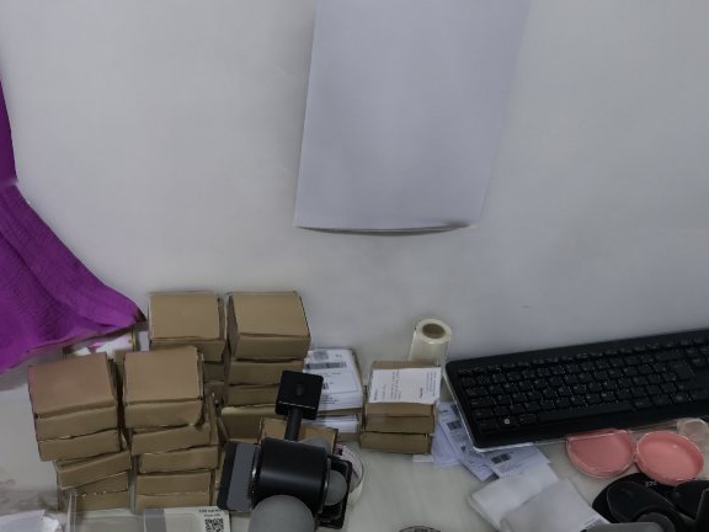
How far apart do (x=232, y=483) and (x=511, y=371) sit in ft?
1.461

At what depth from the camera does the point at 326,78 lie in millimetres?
1160

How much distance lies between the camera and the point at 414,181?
126.8 centimetres

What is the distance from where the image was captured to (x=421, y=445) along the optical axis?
1.376 metres

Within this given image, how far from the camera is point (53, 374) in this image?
1192 mm

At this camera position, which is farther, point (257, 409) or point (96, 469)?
point (257, 409)

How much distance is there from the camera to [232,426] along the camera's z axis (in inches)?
53.16

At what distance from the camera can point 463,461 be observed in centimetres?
138.1

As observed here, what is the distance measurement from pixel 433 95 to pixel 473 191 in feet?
0.463

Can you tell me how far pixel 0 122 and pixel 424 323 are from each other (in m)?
0.547

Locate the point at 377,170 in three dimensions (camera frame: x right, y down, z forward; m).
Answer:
(0.024, -0.100, 1.248)

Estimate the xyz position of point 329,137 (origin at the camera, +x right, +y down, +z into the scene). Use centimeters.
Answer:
(-2.6, -13.0, 120.9)

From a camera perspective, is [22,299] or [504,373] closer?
[22,299]

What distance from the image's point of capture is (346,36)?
1.133 meters

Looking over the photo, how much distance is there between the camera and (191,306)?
128.4cm

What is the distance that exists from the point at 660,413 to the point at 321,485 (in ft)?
1.873

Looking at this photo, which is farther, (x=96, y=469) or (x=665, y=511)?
(x=96, y=469)
